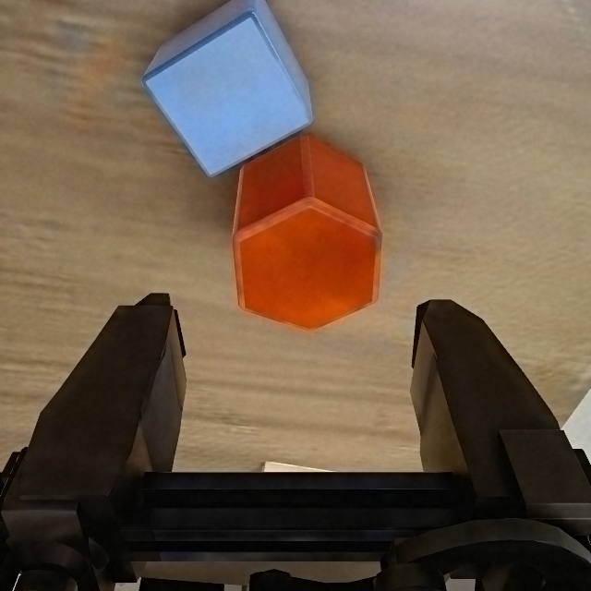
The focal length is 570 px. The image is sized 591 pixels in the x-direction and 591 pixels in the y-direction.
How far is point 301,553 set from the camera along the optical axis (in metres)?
0.091

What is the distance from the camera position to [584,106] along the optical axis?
0.531ft

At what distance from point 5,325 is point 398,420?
0.524 feet

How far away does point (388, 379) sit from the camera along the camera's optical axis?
229 millimetres

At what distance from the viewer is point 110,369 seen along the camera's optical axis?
0.102m

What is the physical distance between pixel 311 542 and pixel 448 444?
0.091 feet

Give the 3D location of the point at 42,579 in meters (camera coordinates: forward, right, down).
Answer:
(0.081, -0.036, 0.040)

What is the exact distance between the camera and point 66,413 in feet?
0.305

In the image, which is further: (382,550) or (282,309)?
(282,309)

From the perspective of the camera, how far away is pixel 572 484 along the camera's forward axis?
0.082 m

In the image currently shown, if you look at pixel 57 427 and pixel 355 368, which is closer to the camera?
pixel 57 427

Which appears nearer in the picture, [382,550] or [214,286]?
[382,550]

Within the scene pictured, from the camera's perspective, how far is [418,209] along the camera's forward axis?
0.595 ft

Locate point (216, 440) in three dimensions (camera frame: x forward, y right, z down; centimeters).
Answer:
(25.0, -3.5, 6.4)

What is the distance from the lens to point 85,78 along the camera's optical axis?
15.4 centimetres

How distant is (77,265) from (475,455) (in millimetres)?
149
